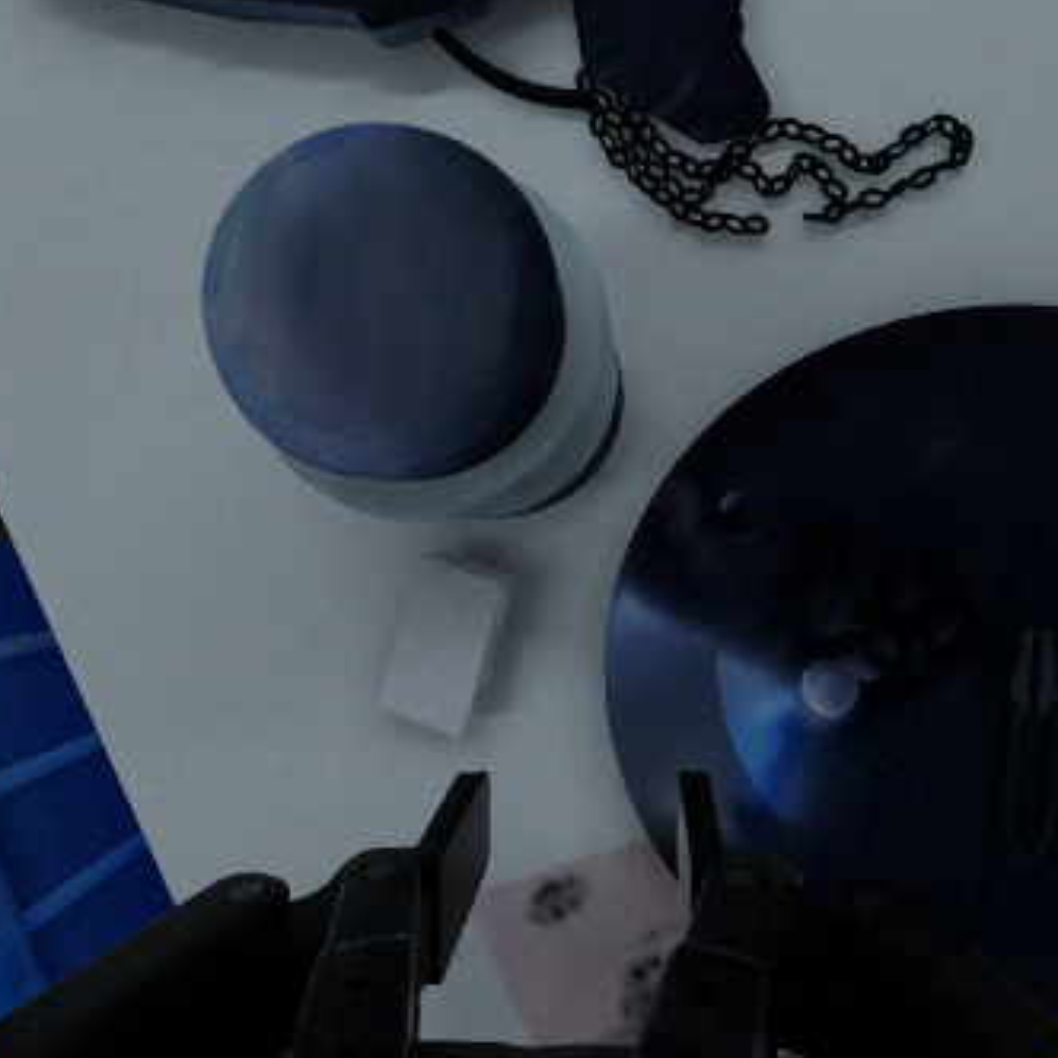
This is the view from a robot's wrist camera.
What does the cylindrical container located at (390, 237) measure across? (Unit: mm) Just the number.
64
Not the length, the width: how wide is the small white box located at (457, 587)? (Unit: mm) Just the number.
32
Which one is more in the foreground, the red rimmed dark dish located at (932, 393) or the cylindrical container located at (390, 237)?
cylindrical container
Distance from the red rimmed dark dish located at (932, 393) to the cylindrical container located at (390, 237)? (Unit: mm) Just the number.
184
